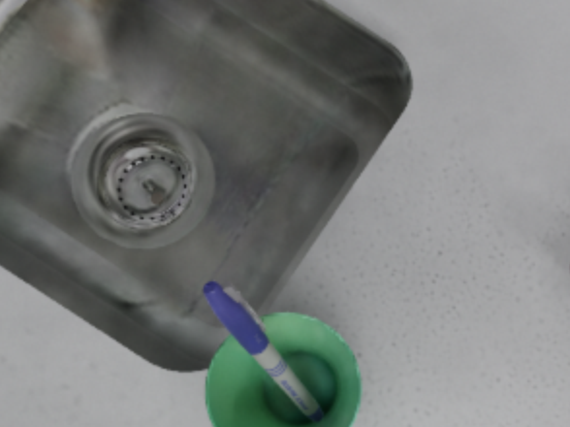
- Distance of the pen seen at (285, 375) relative to the drain strainer seen at (138, 177)?
- Looks like 34.9 centimeters.
- How far away from the viewer does the drain strainer seen at (138, 177) sit?
- The camera is 64.8 centimeters from the drain strainer seen at (138, 177).
- Give the depth of pixel (441, 233) relative to the camera.
- 41.2 centimeters.
- whats closer to the camera the pen seen at (285, 375) or pixel (260, 146)
- That would be the pen seen at (285, 375).
- Distance from pixel (450, 412) to pixel (441, 233)?
- About 11.6 centimeters, straight-line.
